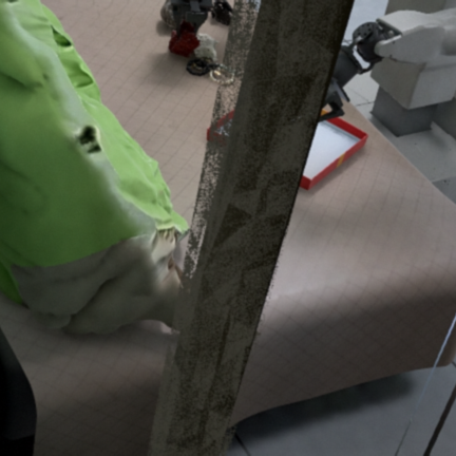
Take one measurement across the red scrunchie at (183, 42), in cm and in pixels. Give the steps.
Physical size ≈ 8.5 cm
Edge pixels: (173, 53), (194, 26)
Size in the image = √((194 - 173)² + (53 - 26)²) = 34 px
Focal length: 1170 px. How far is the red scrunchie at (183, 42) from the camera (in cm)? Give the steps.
Depth = focal length · physical size / size in the image = 1170 · 8.5 / 34 = 292.5 cm
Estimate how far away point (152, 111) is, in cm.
264.2
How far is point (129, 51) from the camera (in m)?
2.84
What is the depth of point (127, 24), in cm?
293.7
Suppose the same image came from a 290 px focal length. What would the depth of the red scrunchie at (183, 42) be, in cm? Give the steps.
Depth = focal length · physical size / size in the image = 290 · 8.5 / 34 = 72.5 cm
